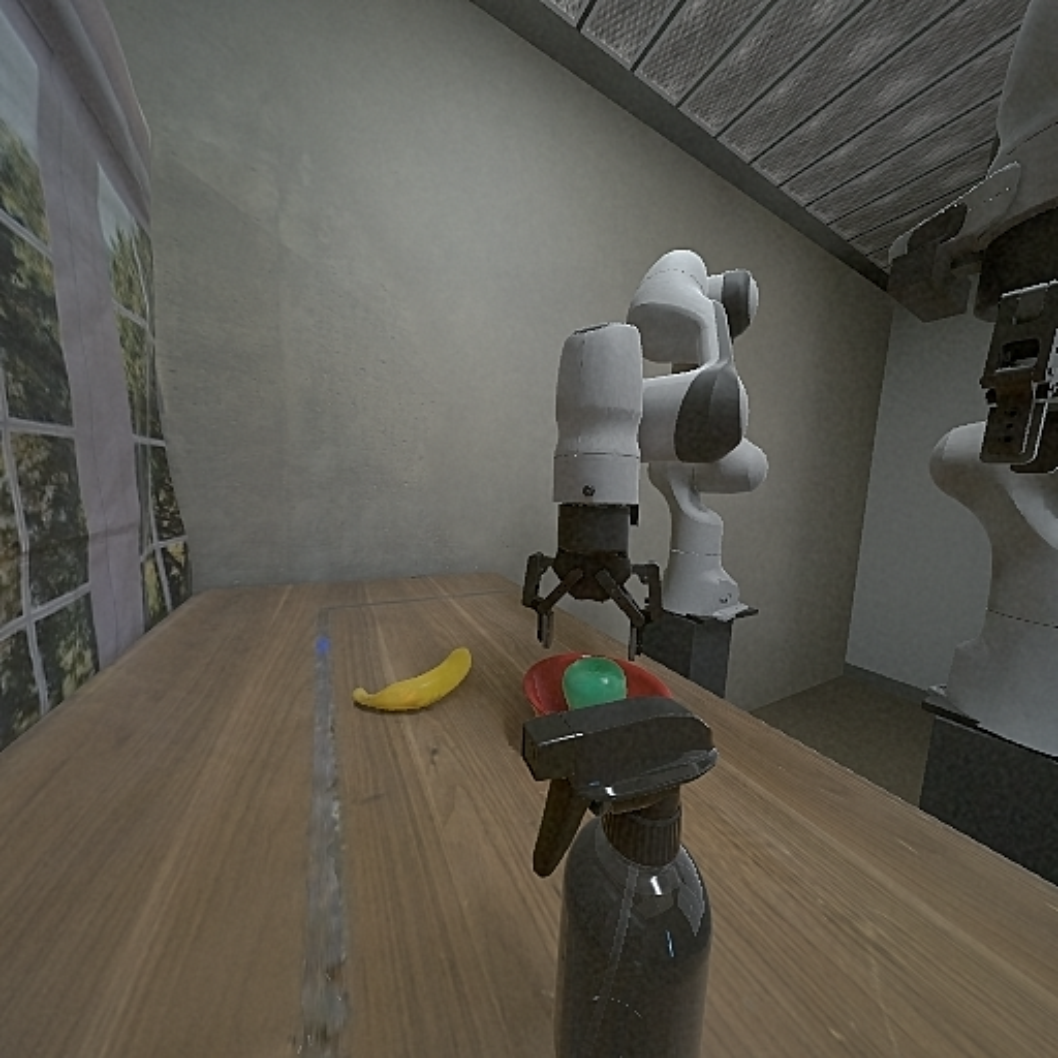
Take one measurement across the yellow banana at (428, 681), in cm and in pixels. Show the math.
Physical size ~ 13.5 cm
Opposite edges: (368, 706), (470, 665)
Size in pixels = sqrt((470 - 368)**2 + (706 - 665)**2) = 110 px
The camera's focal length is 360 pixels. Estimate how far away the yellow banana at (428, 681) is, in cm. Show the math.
Distance from the camera = focal length * physical size / size in pixels = 360 * 13.5 / 110 = 44.2 cm
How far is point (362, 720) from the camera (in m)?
0.411
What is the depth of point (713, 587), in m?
0.811
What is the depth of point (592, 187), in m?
1.196
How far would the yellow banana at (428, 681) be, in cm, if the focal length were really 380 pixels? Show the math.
Distance from the camera = focal length * physical size / size in pixels = 380 * 13.5 / 110 = 46.6 cm
